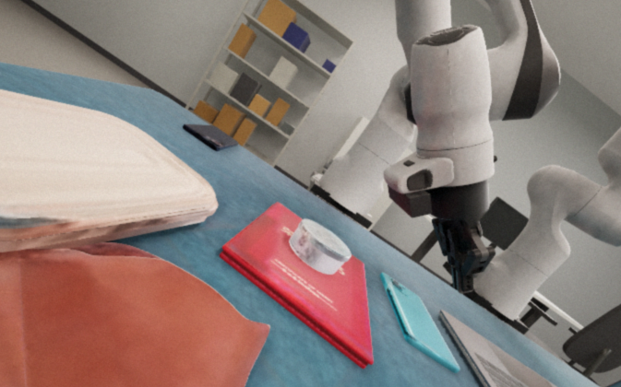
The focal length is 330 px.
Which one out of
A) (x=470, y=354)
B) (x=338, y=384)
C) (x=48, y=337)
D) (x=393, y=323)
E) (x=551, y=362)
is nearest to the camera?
(x=48, y=337)

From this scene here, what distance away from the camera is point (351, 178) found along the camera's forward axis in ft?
2.575

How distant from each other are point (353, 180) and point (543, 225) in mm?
490

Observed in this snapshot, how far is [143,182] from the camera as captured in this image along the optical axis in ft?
0.740

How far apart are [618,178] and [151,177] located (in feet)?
3.246

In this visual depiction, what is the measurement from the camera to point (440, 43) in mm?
373

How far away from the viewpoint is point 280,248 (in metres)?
0.341

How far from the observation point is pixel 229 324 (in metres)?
0.197

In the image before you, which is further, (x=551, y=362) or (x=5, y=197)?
(x=551, y=362)

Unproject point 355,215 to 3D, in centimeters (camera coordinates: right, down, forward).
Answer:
(10.7, 5.3, 80.0)

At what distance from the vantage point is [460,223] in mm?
433

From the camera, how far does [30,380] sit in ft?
0.362

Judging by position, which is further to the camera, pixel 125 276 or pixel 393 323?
pixel 393 323

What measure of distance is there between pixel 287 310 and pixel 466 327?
0.382 metres

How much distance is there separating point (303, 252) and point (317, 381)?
145 millimetres

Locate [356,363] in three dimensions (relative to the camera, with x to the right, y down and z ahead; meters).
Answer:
(0.036, 0.136, 0.262)

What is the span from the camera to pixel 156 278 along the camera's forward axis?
19.2 centimetres
